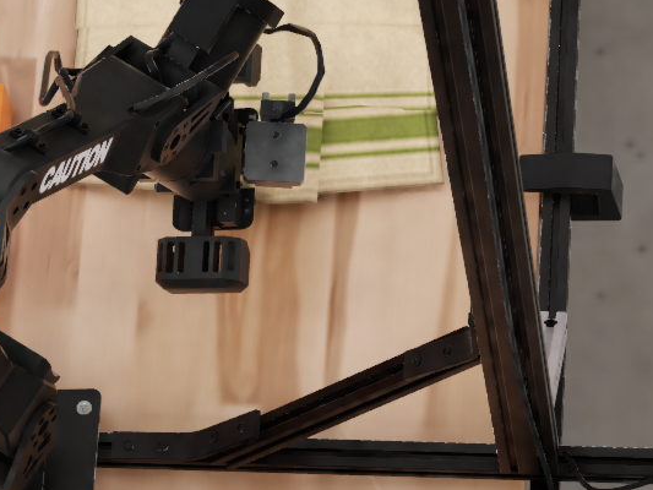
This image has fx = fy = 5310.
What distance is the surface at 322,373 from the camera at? 3.70m
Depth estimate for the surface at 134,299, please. 3.73m
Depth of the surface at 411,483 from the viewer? 3.67m
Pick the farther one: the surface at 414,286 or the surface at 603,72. the surface at 603,72
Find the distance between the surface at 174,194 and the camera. 3.65m
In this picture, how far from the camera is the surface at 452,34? 2.92m
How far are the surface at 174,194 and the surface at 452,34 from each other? 0.75m
